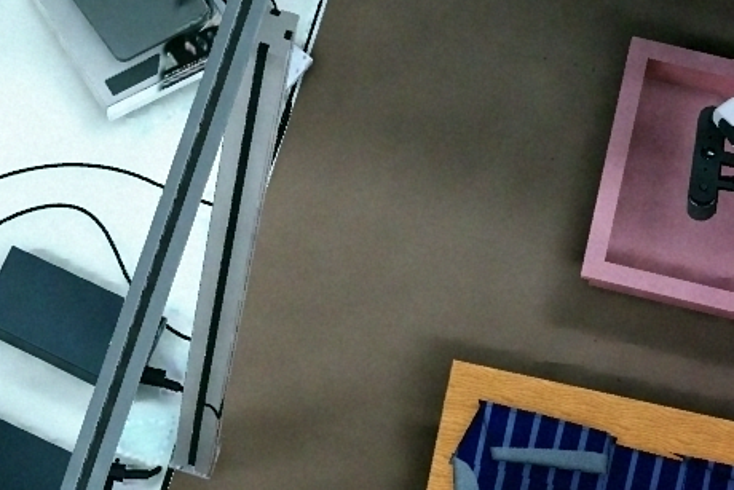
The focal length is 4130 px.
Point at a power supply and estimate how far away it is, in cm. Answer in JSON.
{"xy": [34, 321], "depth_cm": 447.8}
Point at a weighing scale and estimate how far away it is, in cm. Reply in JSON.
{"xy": [85, 50], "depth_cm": 460.4}
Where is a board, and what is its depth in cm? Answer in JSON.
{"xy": [554, 399], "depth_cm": 441.8}
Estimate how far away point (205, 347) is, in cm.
407.7
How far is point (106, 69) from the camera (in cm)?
459.7
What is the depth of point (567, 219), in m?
4.58
